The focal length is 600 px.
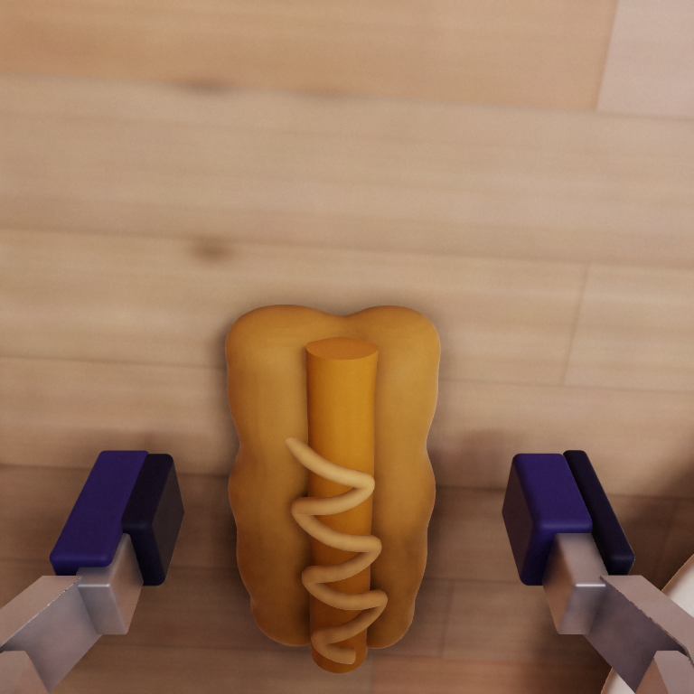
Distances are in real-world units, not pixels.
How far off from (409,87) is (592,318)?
0.07 m

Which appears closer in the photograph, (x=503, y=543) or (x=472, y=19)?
(x=472, y=19)

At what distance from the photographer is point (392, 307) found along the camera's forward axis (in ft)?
0.48

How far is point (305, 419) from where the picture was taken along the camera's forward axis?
0.14m

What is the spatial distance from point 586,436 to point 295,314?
0.281 feet

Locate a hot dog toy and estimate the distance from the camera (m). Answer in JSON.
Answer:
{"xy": [322, 514], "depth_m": 0.138}

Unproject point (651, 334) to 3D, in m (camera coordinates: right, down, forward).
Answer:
(0.077, -0.003, 0.152)

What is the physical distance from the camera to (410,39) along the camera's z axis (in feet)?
0.41

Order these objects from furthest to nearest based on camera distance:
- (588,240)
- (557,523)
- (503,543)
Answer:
(503,543) > (588,240) > (557,523)

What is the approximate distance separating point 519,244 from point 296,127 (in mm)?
58

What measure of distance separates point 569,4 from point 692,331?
8.3cm

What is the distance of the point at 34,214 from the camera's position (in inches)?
5.50

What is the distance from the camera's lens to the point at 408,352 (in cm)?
13.3

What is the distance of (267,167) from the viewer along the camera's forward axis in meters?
0.14

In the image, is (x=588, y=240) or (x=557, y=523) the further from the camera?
(x=588, y=240)

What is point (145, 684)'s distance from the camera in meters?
0.20

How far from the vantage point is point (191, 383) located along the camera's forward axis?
156mm

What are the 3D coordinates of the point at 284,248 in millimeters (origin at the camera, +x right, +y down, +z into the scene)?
(-15, -23, 143)
